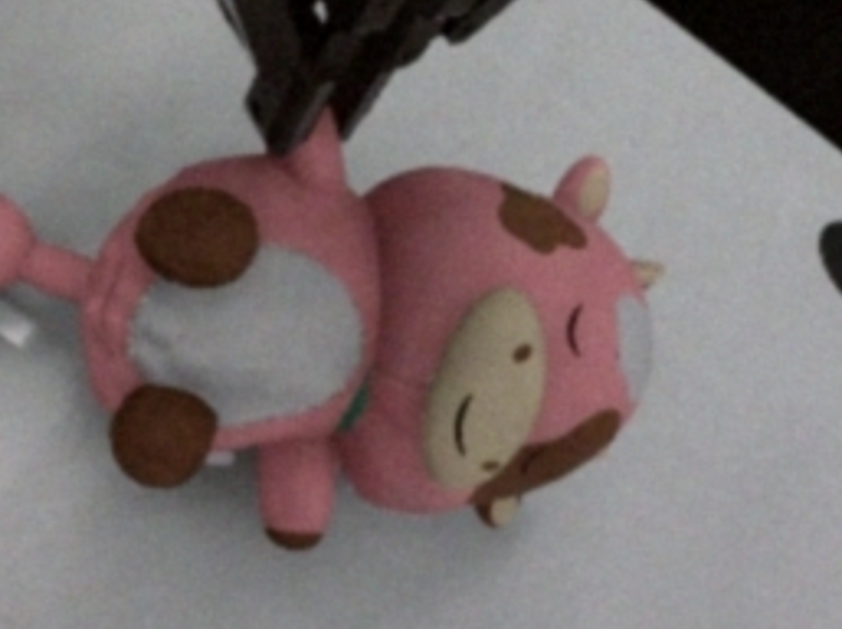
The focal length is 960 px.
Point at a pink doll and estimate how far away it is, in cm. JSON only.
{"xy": [414, 348], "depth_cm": 28.5}
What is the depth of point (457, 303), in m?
0.282
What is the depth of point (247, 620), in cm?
33.5
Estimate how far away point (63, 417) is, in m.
0.338
